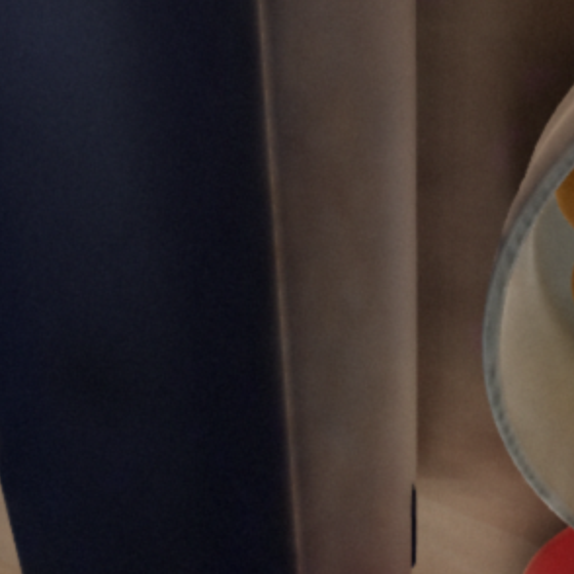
The surface at (539, 157) — depth?
=> ~18.4 centimeters
Estimate the camera's range to the surface at (451, 282).
=> ~24.6 centimeters
I'm checking: the surface at (508, 139) further than 30 centimeters from the camera? Return a boolean.
=> false
Calculate the distance from the surface at (508, 139) to the surface at (96, 157).
=> ~16.9 centimeters
Distance between the surface at (59, 174) and the surface at (539, 157) please
=> ~12.7 centimeters
Find the distance between the surface at (451, 282) and the surface at (122, 463).
=> ~17.3 centimeters
I want to know how far the surface at (59, 174) is from the camera.
=> ~6.8 centimeters
The surface at (204, 496) is how far from the camera?
=> ~8.1 centimeters
